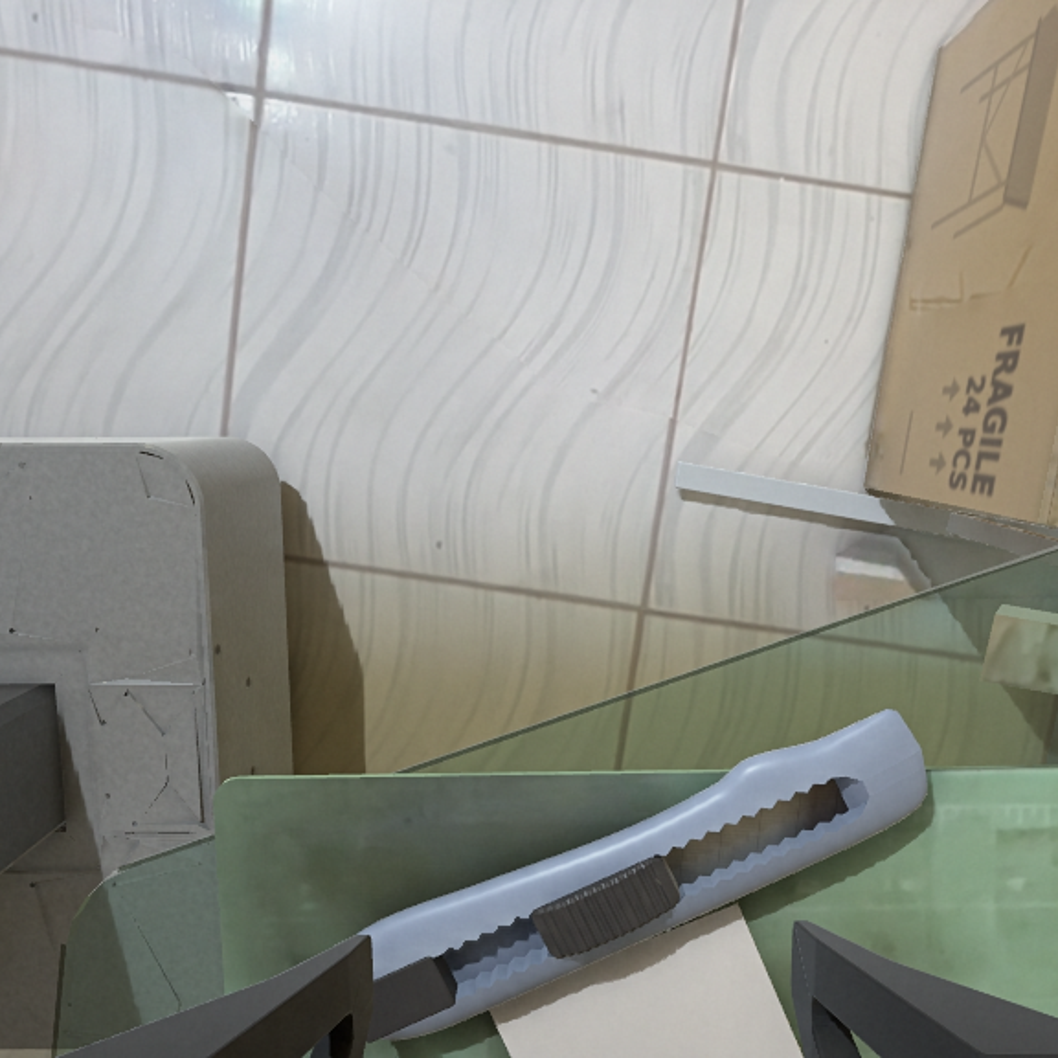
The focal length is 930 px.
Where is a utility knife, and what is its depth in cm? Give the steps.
Pixel: (717, 855)
Opposite edges: (616, 832), (660, 932)
Size in pixels = √((660 − 616)² + (932 − 832)²) = 109 px
Actual size ≈ 2.6 cm
Distance from the camera = focal length × actual size / size in pixels = 930 × 2.6 / 109 = 22.2 cm
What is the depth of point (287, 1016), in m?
0.13
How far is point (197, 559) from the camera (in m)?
0.72
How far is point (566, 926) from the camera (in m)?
0.21
